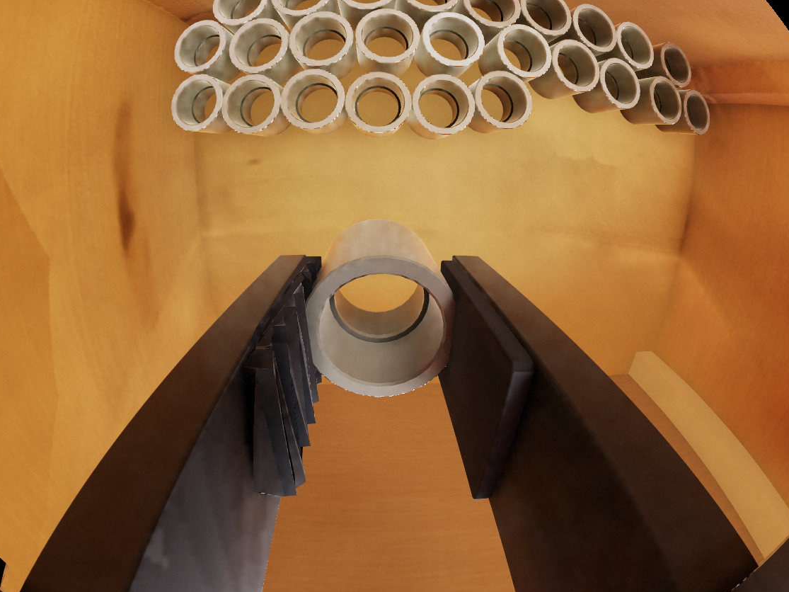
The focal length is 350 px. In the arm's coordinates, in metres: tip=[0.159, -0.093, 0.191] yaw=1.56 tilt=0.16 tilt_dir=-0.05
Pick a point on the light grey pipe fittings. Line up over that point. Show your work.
Light grey pipe fittings: pixel (188, 111)
Spot straight below the gripper: (374, 187)
Error right in the image ≈ -0.106 m
Error up in the image ≈ 0.056 m
Image right, in the arm's axes = (cos(yaw), sin(yaw)) = (cos(1.56), sin(1.56)) = (0.011, 1.000)
Image up, in the arm's axes = (-sin(yaw), cos(yaw)) = (-1.000, 0.011)
Move = error right · image right + error up · image up = -0.106 · (0.011, 1.000) + 0.056 · (-1.000, 0.011) = (-0.057, -0.105) m
New position = tip + move = (0.159, -0.093) + (-0.057, -0.105) = (0.102, -0.198) m
Length of the move = √((-0.057)² + (-0.105)²) = 0.119 m
Lined up to begin with (within 0.02 m)? 0.119 ≥ 0.02, so no
